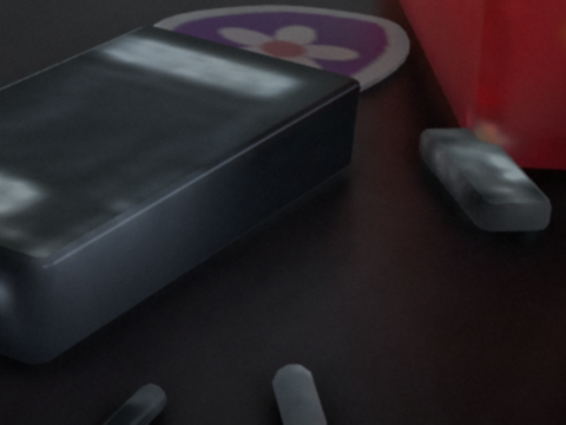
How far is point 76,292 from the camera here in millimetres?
296

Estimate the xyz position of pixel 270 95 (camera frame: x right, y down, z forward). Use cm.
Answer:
(-0.2, -2.2, 36.1)

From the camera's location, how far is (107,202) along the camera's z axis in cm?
30.9

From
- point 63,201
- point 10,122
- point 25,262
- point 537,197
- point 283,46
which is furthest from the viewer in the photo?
point 283,46

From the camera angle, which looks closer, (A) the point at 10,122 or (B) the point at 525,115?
(A) the point at 10,122

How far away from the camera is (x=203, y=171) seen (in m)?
0.33

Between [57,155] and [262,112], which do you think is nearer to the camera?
[57,155]

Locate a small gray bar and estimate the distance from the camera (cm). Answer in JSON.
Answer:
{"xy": [512, 206], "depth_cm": 35.7}

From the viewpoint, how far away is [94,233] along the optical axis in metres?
0.30

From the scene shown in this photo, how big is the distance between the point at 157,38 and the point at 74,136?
0.06m

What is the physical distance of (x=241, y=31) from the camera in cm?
44.6

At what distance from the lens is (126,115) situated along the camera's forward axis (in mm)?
345

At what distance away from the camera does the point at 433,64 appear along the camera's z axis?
1.413 ft

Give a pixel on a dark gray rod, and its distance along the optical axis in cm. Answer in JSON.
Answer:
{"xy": [142, 411], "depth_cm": 28.0}

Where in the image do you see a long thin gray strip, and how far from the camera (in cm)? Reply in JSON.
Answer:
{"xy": [302, 411], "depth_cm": 28.0}

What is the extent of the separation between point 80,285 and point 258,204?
0.190ft

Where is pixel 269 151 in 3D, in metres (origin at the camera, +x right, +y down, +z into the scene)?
(-0.002, -0.011, 0.344)

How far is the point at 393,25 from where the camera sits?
0.46 m

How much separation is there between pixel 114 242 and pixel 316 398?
0.141 ft

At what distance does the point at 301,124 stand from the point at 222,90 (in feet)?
0.06
